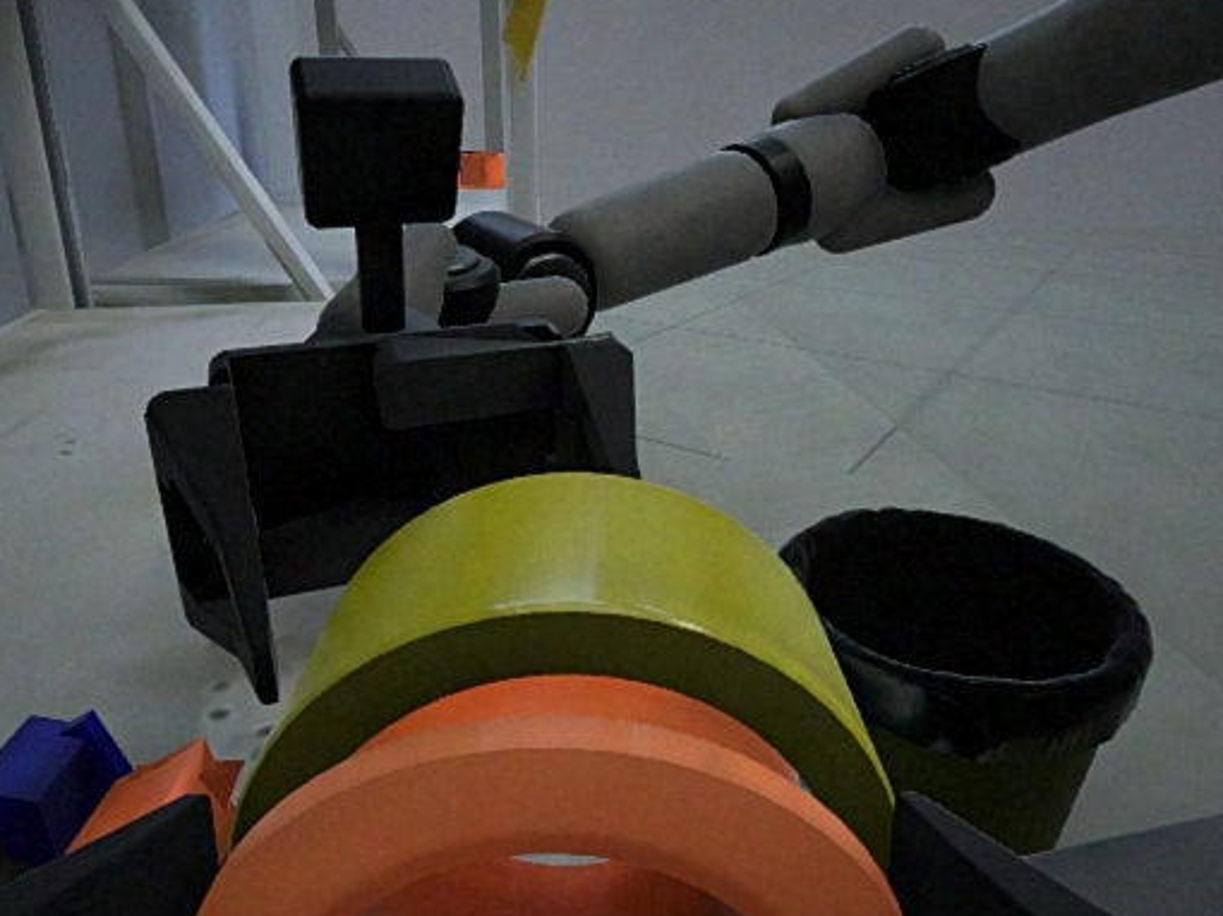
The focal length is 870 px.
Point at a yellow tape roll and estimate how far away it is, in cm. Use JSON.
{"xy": [464, 595], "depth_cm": 11.4}
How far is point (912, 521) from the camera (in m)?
0.845
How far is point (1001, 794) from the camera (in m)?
0.639
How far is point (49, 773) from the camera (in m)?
0.149
